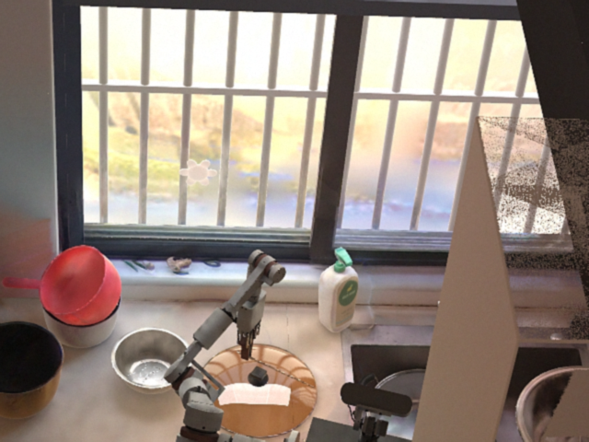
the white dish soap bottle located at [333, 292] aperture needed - 0.11 m.
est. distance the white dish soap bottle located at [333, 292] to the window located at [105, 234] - 0.65 m.
